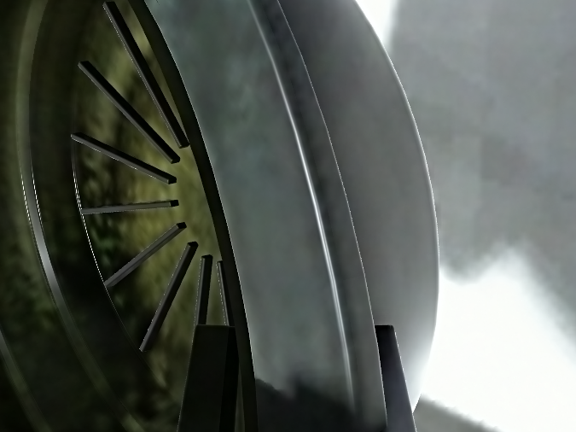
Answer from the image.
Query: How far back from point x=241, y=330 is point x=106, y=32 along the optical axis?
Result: about 0.107 meters
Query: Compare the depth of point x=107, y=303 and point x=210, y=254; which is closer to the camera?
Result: point x=210, y=254
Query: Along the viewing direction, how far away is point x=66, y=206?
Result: about 0.242 meters
